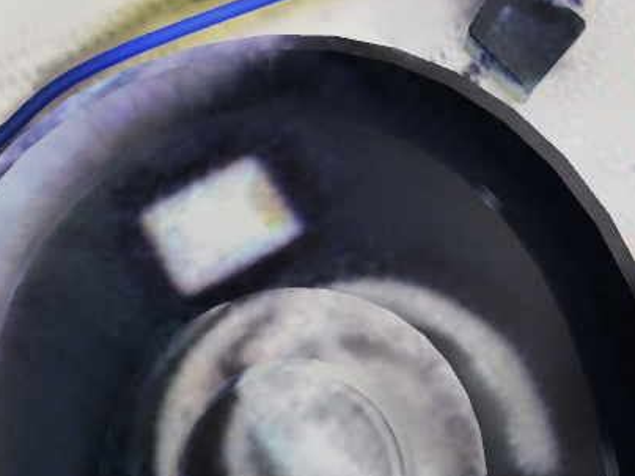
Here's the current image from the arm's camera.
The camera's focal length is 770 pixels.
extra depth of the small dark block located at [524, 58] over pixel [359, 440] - 14 cm
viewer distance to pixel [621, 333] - 8 cm
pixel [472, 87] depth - 8 cm
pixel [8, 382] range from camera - 8 cm
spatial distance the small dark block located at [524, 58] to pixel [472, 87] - 13 cm
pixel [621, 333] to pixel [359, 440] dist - 3 cm
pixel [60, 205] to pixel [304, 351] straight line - 3 cm
